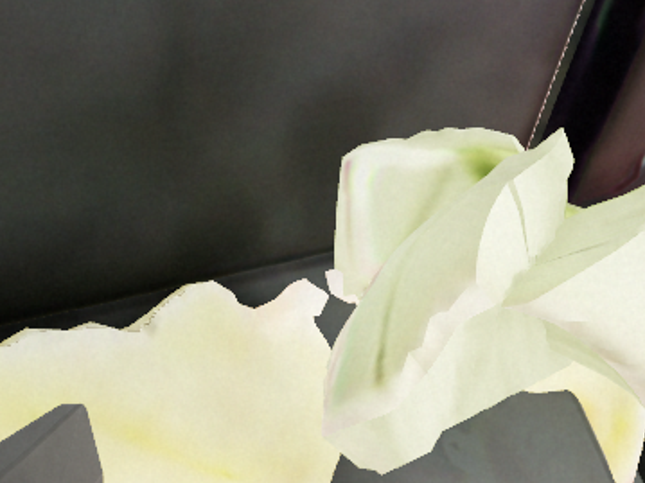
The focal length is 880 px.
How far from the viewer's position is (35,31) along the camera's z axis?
311 mm

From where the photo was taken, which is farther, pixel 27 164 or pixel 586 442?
pixel 586 442

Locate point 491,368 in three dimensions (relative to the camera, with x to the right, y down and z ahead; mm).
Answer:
(43, 33, 224)

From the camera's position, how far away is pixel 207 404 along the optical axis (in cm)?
36.1

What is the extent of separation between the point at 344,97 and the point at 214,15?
0.255ft

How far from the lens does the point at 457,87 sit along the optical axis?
16.53 inches

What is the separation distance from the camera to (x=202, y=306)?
0.39 meters

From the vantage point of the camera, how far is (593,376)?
1.536ft

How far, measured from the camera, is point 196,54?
344 mm

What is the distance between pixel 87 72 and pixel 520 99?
0.726 ft

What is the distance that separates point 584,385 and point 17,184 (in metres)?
0.30

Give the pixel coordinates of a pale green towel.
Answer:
[444,284]

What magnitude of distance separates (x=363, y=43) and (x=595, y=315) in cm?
21.8

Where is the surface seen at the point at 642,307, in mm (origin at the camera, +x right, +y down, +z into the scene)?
(71, 15, 190)

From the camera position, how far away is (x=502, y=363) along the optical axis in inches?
8.93

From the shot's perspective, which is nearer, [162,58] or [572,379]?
[162,58]

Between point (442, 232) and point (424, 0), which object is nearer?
point (442, 232)

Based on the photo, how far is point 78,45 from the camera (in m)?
0.32
